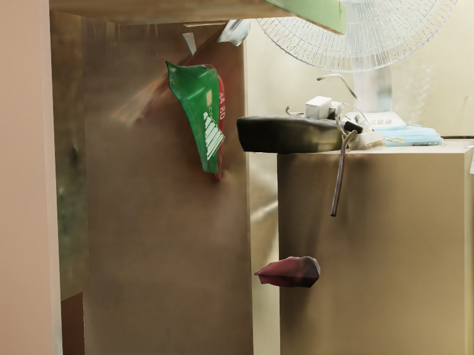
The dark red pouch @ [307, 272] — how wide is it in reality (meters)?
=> 0.05 meters
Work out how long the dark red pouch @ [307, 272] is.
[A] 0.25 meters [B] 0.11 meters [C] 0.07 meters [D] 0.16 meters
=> [B] 0.11 meters
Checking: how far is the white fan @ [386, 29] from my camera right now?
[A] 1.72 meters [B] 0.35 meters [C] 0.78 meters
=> [A] 1.72 meters
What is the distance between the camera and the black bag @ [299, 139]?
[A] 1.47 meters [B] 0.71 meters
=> [A] 1.47 meters
